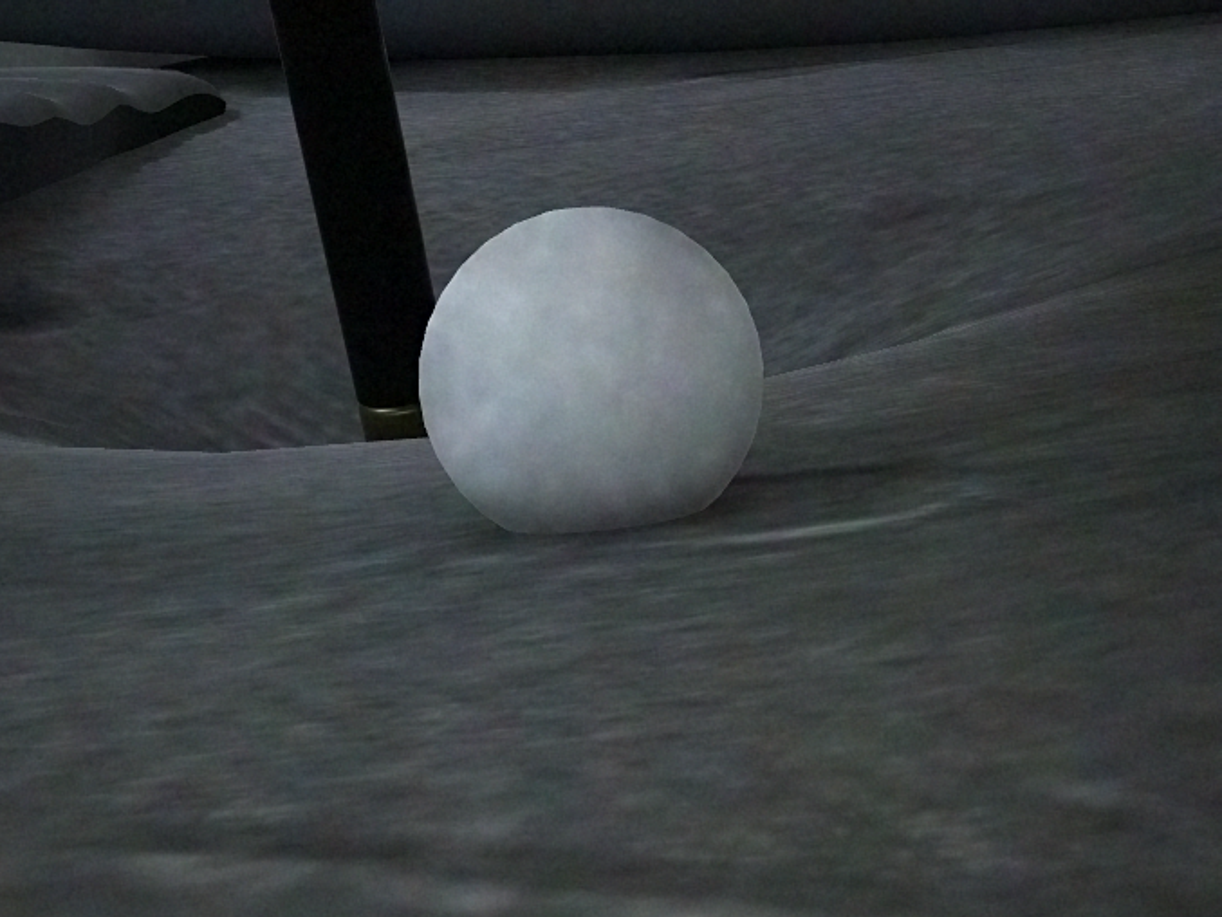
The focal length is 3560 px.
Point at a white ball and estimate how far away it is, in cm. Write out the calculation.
Pixel: (609, 342)
Opposite edges: (419, 370), (763, 370)
Size in the image = 763 - 419 = 344 px
Real size ≈ 4.3 cm
Distance from the camera = focal length × real size / size in the image = 3560 × 4.3 / 344 = 44.5 cm
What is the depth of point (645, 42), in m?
1.209
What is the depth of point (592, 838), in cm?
29.0
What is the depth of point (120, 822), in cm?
31.0
